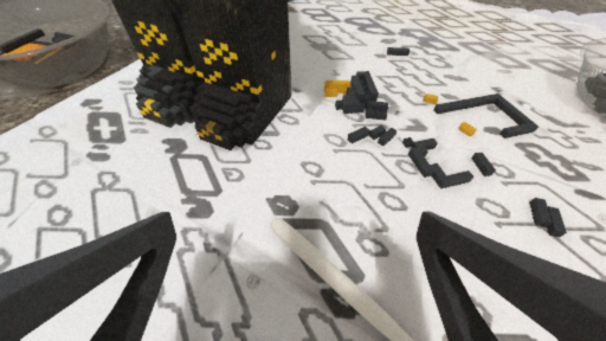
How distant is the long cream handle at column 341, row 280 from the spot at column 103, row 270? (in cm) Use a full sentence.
Measured point to point, the spot at column 103, row 270 and the long cream handle at column 341, row 280 are 13.4 centimeters apart.
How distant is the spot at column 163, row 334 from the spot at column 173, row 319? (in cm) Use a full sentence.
Measured point to point, the spot at column 173, row 319 and the spot at column 163, row 334 are 0.9 centimeters apart.
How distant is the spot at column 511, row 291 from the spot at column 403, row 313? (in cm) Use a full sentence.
Measured point to point, the spot at column 403, row 313 and the spot at column 511, row 291 are 12.4 centimeters apart.
